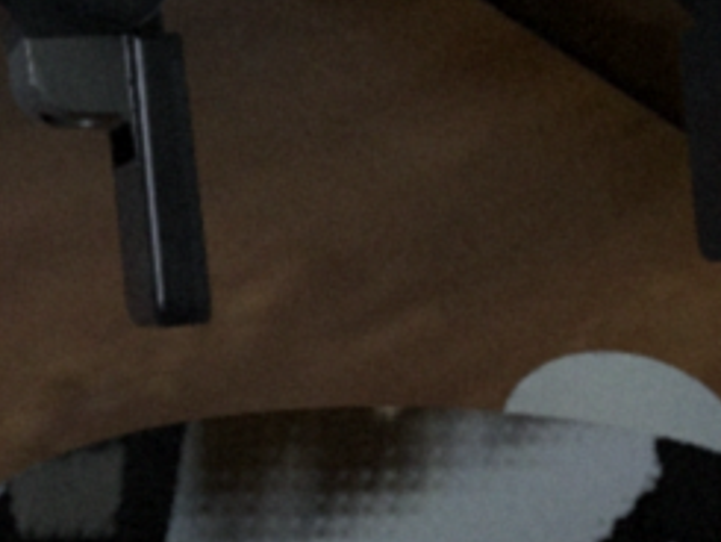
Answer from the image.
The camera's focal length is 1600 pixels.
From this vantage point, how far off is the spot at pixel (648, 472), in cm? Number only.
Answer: 13.8
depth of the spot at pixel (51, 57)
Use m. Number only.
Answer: 0.209
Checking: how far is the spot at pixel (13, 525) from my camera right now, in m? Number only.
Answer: 0.120
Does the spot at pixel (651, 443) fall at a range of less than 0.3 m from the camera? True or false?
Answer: true
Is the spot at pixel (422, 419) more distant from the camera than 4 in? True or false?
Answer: true
